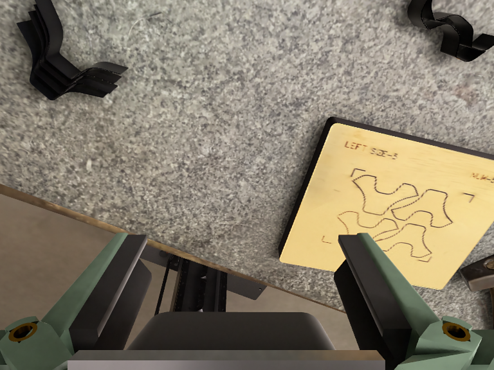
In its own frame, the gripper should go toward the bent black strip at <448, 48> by sixteen centimetres to the right and eight centimetres up.
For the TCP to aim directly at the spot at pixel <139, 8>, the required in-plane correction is eight centimetres to the left and eleven centimetres up.
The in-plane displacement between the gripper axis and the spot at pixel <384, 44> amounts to eleven centimetres to the right and eight centimetres up.
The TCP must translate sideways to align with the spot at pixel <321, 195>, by seven centimetres to the right.
